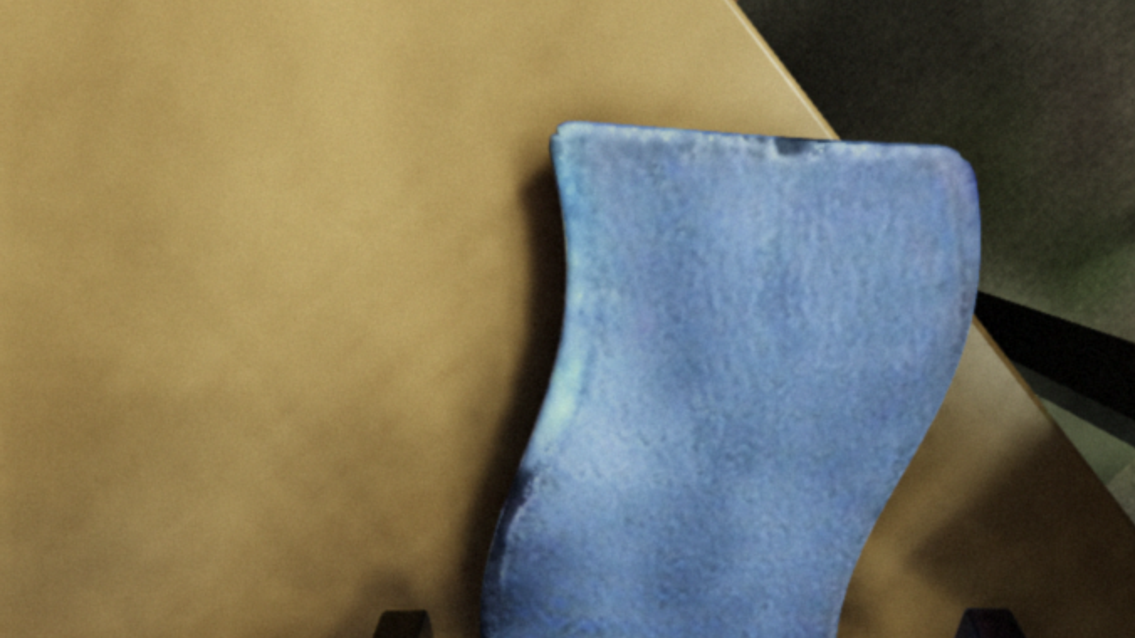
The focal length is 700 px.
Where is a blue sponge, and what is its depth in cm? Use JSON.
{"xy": [645, 581], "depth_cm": 11.6}
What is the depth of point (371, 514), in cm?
13.6
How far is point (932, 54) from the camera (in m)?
0.804
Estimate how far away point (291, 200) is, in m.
0.120
